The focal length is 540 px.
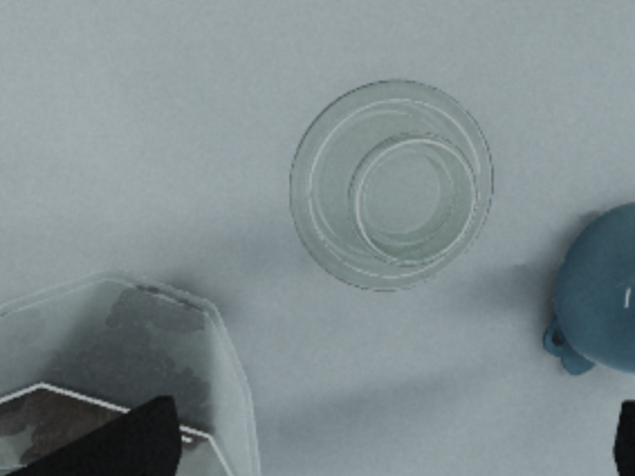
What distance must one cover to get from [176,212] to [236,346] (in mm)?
72

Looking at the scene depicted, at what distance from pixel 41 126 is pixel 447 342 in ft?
0.708

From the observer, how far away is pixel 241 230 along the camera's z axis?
10.18 inches

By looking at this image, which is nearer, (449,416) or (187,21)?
(187,21)

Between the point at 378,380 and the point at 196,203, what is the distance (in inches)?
5.21

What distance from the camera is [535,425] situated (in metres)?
0.319

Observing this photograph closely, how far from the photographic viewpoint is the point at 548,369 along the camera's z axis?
0.310 metres

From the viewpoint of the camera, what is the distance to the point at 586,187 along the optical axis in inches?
11.11

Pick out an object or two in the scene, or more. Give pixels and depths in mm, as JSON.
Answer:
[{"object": "blue funnel", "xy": [618, 315], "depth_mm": 260}, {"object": "clear jar lid", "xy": [420, 171], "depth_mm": 215}]

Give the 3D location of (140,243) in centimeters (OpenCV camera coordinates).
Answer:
(-7.5, 0.3, 25.3)

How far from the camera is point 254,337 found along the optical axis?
274mm

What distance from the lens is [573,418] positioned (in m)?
0.323

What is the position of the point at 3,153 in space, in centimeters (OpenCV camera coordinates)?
(-12.2, -3.3, 23.6)

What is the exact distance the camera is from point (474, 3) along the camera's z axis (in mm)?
247

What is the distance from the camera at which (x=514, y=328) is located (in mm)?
298

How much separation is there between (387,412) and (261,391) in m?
0.070
